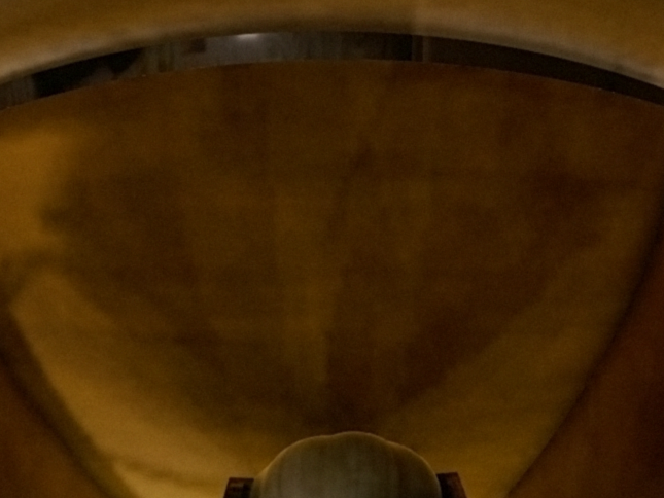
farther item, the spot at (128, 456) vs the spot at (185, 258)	the spot at (128, 456)
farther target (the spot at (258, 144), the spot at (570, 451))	the spot at (570, 451)
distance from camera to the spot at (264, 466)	13.6 centimetres
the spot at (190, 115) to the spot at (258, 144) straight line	1.5 centimetres
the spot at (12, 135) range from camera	6.8 centimetres
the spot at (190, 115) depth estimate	7.0 centimetres
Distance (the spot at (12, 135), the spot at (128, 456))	14.3 centimetres
